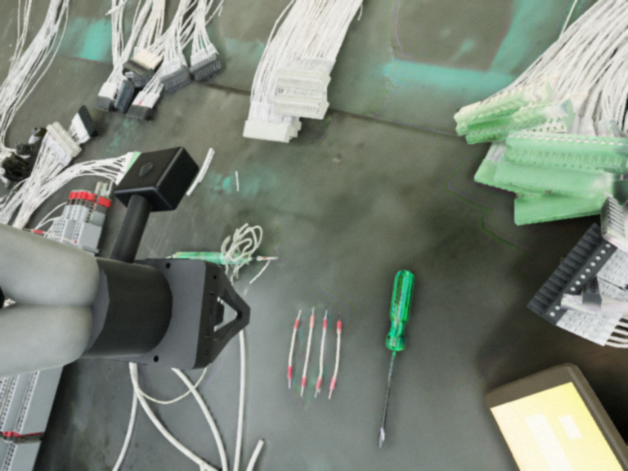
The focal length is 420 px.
lens-to-green plug harness at pixel (562, 149) distance: 11.6 inches
farther item, the white wire harness at pixel (123, 94) vs the white harnesses at pixel (288, 100): the white wire harness
point (403, 388) distance from lens: 13.6 inches
point (136, 163) depth: 11.3 inches
the white wire harness at pixel (123, 94) distance from the green plug harness at pixel (562, 149): 23.7 inches
spatial distance the white harnesses at pixel (288, 100) to point (403, 388): 11.6 inches
